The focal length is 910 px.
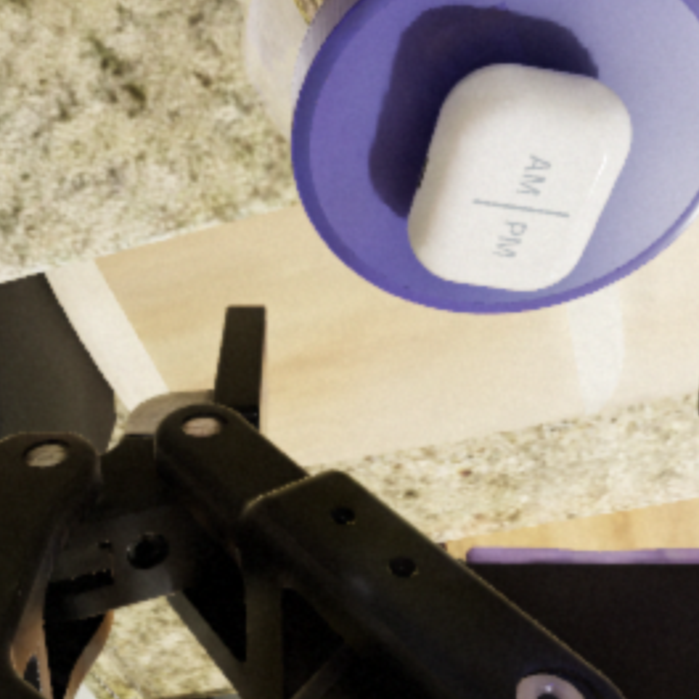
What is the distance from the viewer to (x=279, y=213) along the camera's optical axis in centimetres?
55.8

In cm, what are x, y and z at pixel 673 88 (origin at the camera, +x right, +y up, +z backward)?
(7.8, 6.4, -21.9)

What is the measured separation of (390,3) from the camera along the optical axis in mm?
201

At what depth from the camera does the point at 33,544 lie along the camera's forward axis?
96 mm

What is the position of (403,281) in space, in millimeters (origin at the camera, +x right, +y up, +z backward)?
(15, 20, -259)

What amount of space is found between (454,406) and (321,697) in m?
0.608

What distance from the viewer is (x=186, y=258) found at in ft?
1.907

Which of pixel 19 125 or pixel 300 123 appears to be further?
pixel 19 125

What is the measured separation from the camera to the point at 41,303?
1.912ft

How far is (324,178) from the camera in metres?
0.234

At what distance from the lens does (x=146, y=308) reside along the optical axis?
0.610 m

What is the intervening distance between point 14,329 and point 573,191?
16.53 inches

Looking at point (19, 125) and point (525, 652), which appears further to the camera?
point (19, 125)

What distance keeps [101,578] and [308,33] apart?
6.18 inches

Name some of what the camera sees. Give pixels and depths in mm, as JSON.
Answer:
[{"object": "pill box", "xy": [528, 218], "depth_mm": 218}]

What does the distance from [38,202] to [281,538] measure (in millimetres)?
390

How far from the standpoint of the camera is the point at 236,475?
10.7 cm

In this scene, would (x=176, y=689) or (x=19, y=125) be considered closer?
(x=19, y=125)
